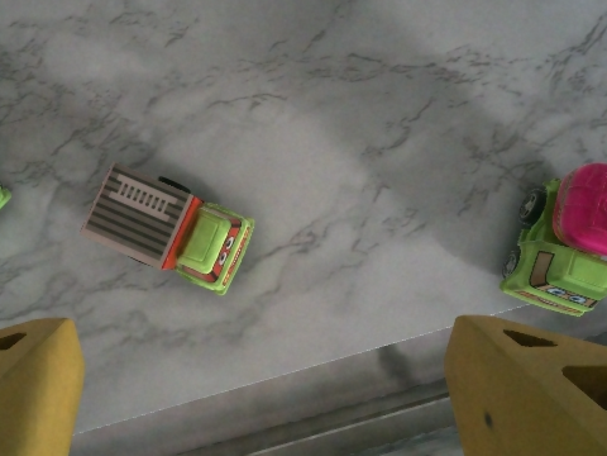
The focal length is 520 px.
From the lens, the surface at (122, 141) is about 200 millimeters away.
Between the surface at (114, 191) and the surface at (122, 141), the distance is 46 millimeters.
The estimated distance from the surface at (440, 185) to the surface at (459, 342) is 123 millimeters.
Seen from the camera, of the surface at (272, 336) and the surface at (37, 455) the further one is the surface at (272, 336).
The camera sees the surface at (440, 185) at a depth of 204 millimeters.
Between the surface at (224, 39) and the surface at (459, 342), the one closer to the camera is the surface at (459, 342).
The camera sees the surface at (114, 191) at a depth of 162 millimeters.
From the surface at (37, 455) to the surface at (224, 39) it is 170 millimeters.
